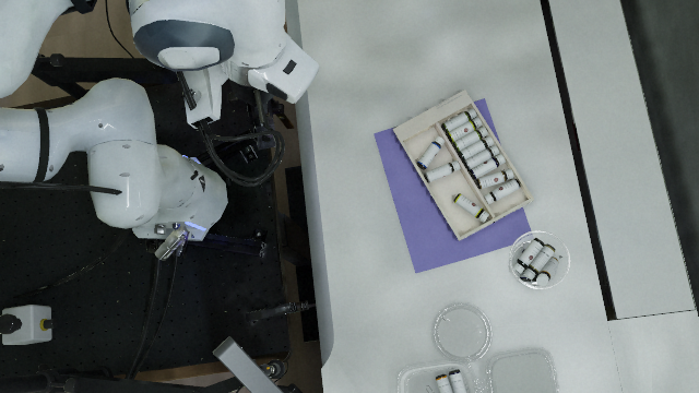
### How far does the surface at x=240, y=292 lie from the point of view of this shot (feet)? Tell me briefly.
Roughly 4.4 feet.

### What's the camera's distance to the white bottle @ x=477, y=145 (feet)? Tell me briefly.
4.5 feet.

### distance from camera to the surface at x=68, y=206 (feet)? Answer in a sentence.
It's 4.8 feet away.

